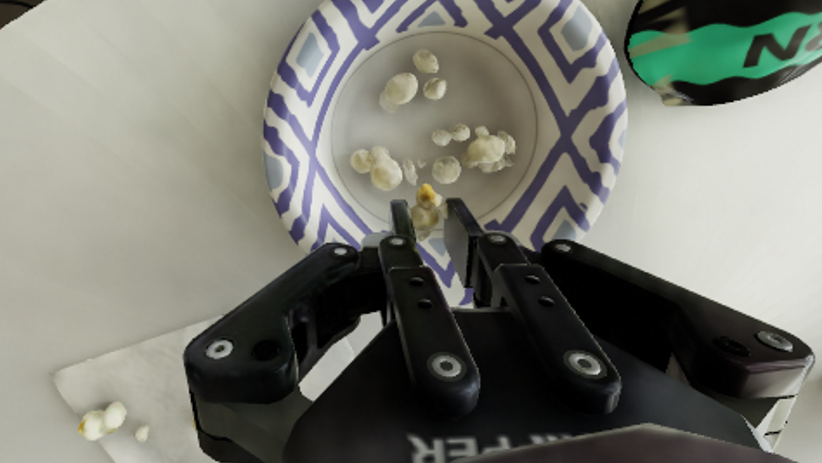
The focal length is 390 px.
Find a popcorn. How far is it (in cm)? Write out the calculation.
Location: (406, 85)
Edges: (381, 107), (414, 74)
Apparent span = √((414 − 381)² + (107 − 74)²) = 47 px
Physical span ≈ 2.2 cm
Depth = focal length × physical span ÷ apparent span = 390 × 2.2 ÷ 47 = 18.3 cm
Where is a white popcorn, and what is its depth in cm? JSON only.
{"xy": [110, 420], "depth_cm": 23.5}
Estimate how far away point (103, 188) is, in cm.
20.3
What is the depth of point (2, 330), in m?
0.23
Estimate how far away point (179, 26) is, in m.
0.18
